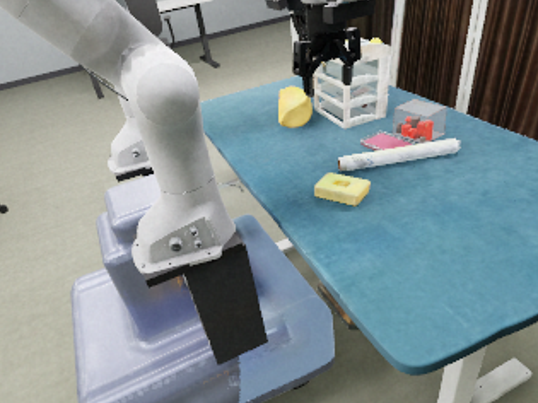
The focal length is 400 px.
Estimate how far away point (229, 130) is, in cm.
135.1
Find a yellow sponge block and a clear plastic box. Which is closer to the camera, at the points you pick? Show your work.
Yellow sponge block: at (356, 188), depth: about 89.9 cm
Clear plastic box: at (432, 118), depth: about 105.8 cm
Compare the depths: 89.9 < 105.8
Closer to the camera: yellow sponge block
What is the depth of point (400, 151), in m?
1.01
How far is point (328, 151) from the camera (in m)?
1.13
